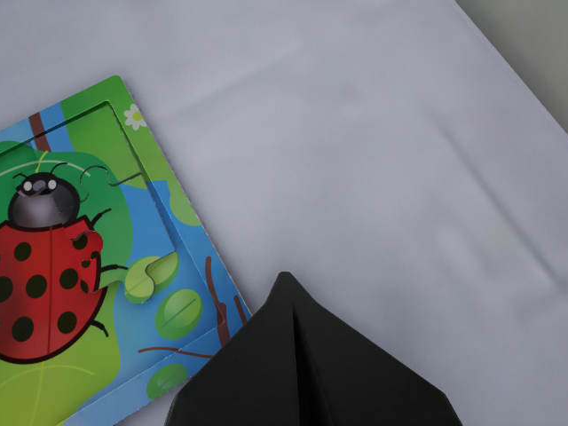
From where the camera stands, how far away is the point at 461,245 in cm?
14.1

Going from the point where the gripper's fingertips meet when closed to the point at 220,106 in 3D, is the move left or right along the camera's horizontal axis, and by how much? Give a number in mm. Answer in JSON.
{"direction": "left", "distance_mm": 34}

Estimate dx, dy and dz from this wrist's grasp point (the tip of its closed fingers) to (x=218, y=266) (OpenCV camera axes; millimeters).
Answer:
(-29, -6, 8)

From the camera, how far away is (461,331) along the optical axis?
5.20 inches

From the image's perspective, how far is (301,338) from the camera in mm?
67

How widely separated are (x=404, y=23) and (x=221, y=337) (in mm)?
190

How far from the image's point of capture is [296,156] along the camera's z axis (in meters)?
0.146

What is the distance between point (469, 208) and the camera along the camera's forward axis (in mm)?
145

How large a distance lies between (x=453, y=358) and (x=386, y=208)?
7.0 centimetres

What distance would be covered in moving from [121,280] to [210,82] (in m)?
0.108

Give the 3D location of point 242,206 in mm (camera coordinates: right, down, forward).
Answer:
(-20, -3, 139)

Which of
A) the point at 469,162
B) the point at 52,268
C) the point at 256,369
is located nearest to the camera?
the point at 256,369

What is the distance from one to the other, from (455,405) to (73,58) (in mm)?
251

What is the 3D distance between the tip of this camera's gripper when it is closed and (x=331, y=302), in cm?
2.7

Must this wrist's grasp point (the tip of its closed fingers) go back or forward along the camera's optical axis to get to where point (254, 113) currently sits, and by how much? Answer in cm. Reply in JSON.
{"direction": "forward", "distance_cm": 3.1}

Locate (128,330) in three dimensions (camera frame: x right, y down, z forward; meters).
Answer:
(-0.068, 0.051, 0.122)

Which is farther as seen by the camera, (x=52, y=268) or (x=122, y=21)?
(x=122, y=21)

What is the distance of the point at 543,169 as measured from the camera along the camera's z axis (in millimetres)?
151

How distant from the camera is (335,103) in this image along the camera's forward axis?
154 millimetres

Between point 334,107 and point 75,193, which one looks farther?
point 334,107

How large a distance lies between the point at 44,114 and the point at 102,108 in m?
0.029

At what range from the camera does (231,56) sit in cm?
15.7

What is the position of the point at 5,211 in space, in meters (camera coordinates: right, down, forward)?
(-0.132, -0.001, 0.130)

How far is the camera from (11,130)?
0.137 m

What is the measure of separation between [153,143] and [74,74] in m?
0.065

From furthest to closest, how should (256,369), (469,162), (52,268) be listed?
(469,162) > (52,268) > (256,369)
